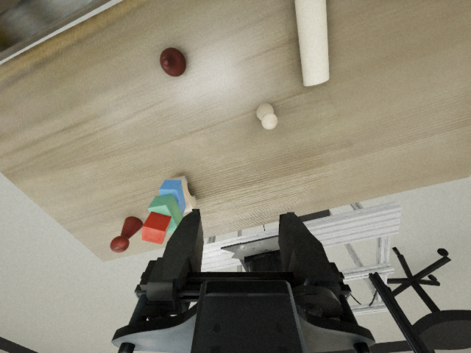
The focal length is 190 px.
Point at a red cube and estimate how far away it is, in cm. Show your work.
Pixel: (154, 233)
Opposite edges: (151, 242), (159, 213)
Size in the image = √((159 - 151)² + (242 - 213)²) = 30 px
Actual size ≈ 4.1 cm
Depth = focal length · actual size / size in the image = 190 · 4.1 / 30 = 26.0 cm
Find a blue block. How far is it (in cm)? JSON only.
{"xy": [178, 189], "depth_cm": 29.6}
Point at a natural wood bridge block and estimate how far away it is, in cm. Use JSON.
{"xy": [189, 200], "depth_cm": 33.7}
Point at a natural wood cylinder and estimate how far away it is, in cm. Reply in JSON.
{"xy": [309, 48], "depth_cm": 21.5}
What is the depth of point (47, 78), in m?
0.263
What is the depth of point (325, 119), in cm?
28.4
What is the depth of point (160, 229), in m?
0.251
